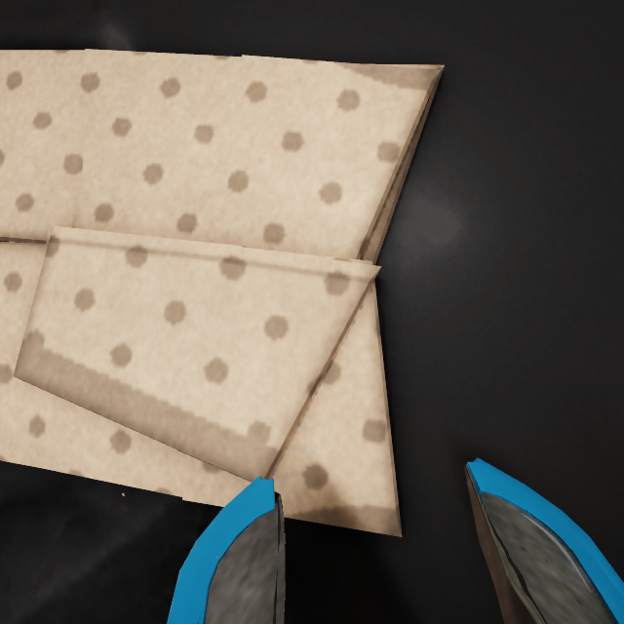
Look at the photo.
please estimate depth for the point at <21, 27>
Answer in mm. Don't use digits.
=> One hundred eighty-five millimetres.
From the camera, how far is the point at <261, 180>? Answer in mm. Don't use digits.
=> One hundred fifty-two millimetres.
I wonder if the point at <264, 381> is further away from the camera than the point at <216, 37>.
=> No.
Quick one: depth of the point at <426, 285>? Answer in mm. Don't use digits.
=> One hundred forty-nine millimetres.
